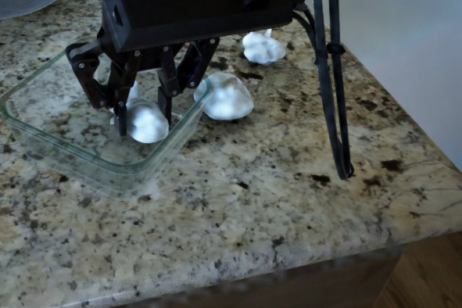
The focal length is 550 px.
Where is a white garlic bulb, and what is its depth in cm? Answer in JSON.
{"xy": [256, 48], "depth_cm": 64.5}
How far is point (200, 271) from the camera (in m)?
0.446
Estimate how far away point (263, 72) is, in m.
0.654
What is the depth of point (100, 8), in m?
0.753
